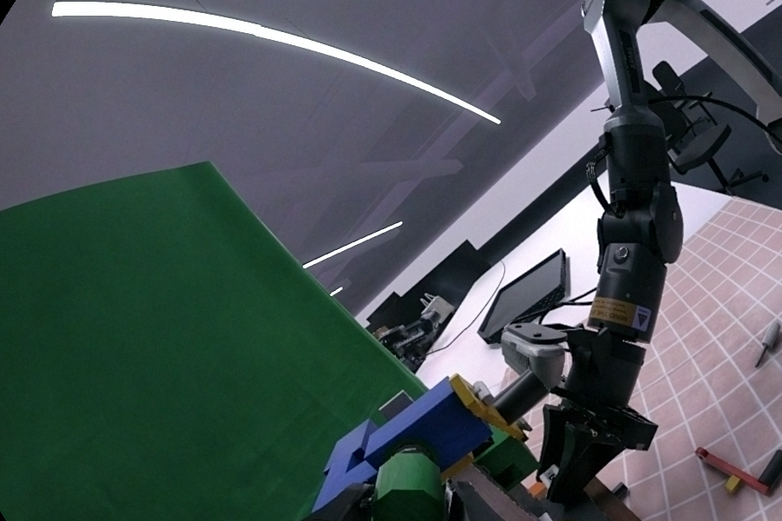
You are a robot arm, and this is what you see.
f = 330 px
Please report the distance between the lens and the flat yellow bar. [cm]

13.7

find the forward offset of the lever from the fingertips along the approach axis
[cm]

6.7

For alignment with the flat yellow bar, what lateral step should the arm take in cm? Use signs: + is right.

+5.0

